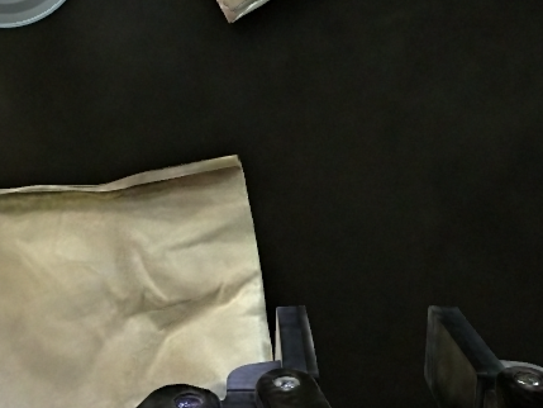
**Distance of the spot at pixel 119,179 from the lens (centimeters)?**
Roughly 27.5 centimetres from the viewpoint.

**Can you measure the spot at pixel 413,351 to the spot at pixel 371,397 (centimeters)?**
Somewhere around 2.5 centimetres.

**Let me know the depth of the spot at pixel 368,306. I need it in centimeters.**
Approximately 26.8 centimetres.

